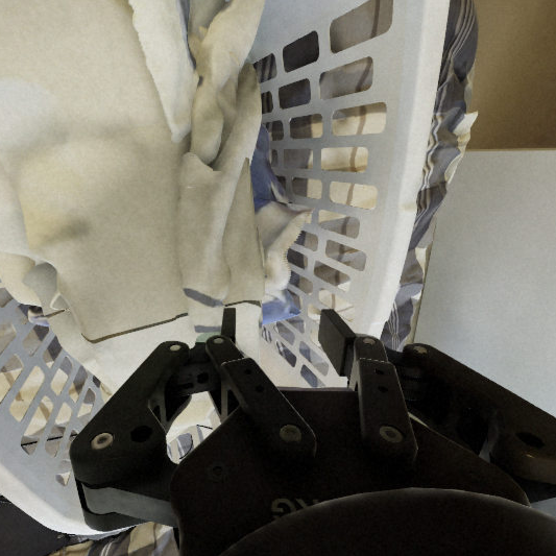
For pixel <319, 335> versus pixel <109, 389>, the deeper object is pixel <109, 389>.
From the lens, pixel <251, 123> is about 156mm away.
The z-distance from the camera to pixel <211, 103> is 142mm.
